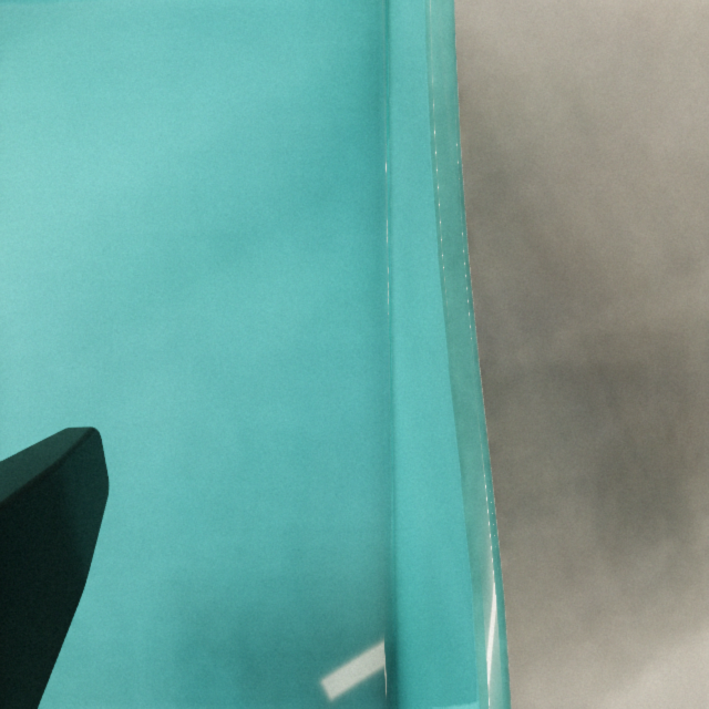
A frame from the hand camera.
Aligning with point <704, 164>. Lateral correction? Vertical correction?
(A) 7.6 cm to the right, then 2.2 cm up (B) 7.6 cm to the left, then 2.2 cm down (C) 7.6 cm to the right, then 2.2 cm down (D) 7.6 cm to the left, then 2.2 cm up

(A) 7.6 cm to the right, then 2.2 cm up

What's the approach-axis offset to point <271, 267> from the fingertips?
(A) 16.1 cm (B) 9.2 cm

(B) 9.2 cm

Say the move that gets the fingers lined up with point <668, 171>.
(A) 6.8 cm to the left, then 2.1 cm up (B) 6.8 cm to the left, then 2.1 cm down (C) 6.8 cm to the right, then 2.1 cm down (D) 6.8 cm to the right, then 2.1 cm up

(D) 6.8 cm to the right, then 2.1 cm up

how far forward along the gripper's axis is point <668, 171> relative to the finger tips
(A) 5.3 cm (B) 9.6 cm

(B) 9.6 cm

